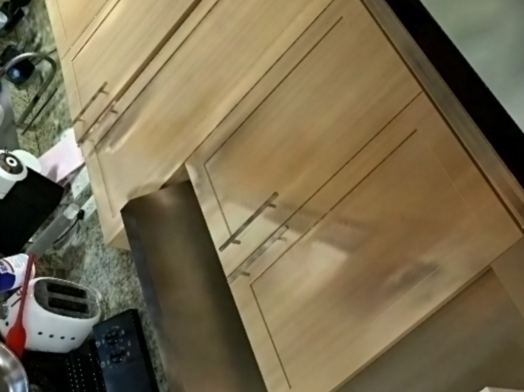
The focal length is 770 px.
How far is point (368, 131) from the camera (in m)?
1.63
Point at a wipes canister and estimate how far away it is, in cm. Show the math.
Pixel: (8, 273)
Endpoints: (2, 258), (12, 288)
Size in the image = √((12 - 2)² + (288 - 258)²) = 32 px
Actual size ≈ 10.4 cm
Distance = focal length · actual size / size in the image = 770 · 10.4 / 32 = 250.2 cm
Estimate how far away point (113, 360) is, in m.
2.36
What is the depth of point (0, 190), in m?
2.58
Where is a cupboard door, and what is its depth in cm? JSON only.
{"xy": [208, 73], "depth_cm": 209.4}
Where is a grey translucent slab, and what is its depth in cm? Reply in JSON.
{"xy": [43, 241], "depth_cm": 272.6}
